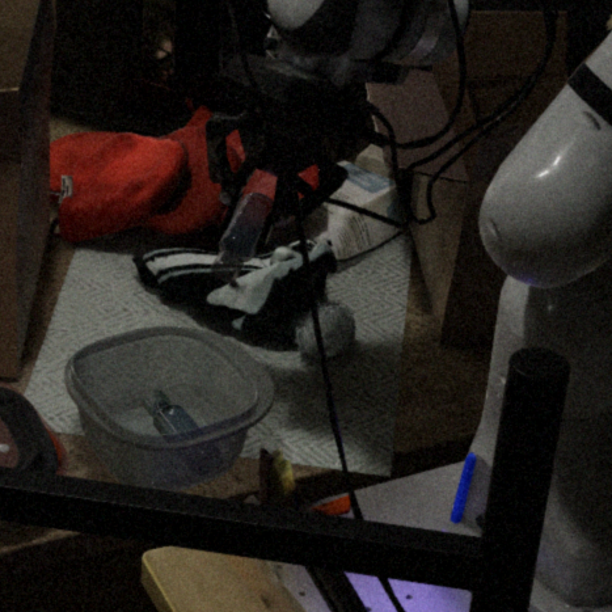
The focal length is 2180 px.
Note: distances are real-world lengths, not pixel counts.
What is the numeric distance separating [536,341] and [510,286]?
57mm

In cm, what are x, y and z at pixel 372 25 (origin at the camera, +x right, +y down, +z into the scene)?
(5.4, -22.7, 176.4)

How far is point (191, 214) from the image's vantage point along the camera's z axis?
232.2cm

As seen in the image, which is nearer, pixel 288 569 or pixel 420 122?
pixel 288 569

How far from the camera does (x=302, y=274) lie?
7.202ft

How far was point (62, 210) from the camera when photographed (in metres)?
2.38

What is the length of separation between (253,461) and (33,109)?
1.300ft

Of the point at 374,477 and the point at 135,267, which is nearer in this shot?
the point at 374,477

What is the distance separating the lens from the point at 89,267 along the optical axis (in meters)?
2.34

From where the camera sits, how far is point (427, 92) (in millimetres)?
2339

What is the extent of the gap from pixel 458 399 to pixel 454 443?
0.234 feet

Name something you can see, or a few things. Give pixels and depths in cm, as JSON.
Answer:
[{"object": "red oven mitt", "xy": [97, 202], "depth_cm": 235.3}, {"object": "clear food container", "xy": [97, 374], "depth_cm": 207.1}]

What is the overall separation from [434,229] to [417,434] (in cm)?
28.4

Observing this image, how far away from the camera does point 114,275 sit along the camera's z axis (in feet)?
7.65

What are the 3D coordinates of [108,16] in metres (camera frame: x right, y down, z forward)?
(-0.228, -0.334, 2.521)

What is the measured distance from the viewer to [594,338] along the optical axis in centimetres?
172.9

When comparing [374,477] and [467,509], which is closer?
[467,509]

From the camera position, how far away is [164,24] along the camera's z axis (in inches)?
96.66
